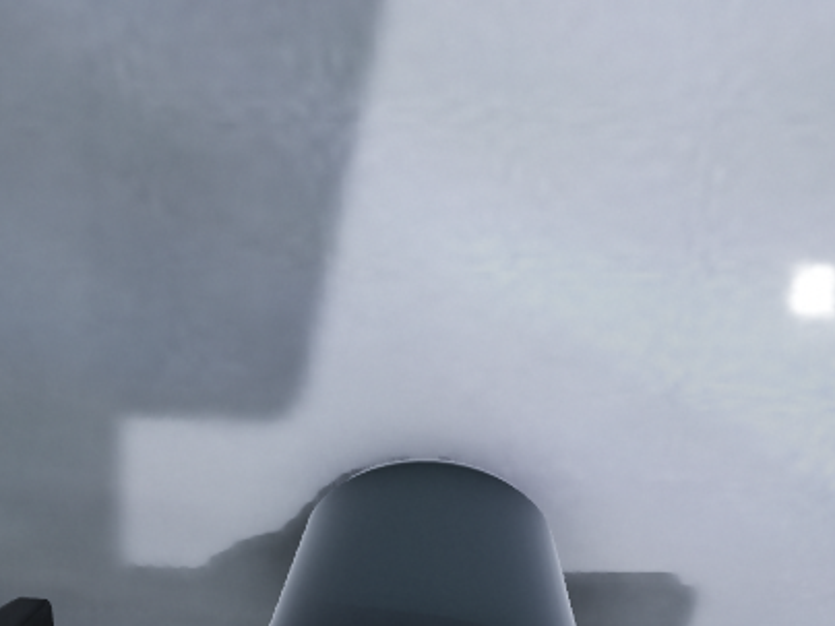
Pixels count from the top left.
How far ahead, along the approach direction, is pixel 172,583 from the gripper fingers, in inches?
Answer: Still 0.8 inches.
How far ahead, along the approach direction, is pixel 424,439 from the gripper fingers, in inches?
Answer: Still 0.5 inches.
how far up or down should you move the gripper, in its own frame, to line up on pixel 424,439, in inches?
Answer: It's 0.7 inches up in the gripper's frame.
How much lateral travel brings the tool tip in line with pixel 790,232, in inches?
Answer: Best guess: 1.2 inches to the right.
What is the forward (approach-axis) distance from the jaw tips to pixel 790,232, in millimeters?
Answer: 6 millimeters.
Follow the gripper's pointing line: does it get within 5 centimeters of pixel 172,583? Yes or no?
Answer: Yes.
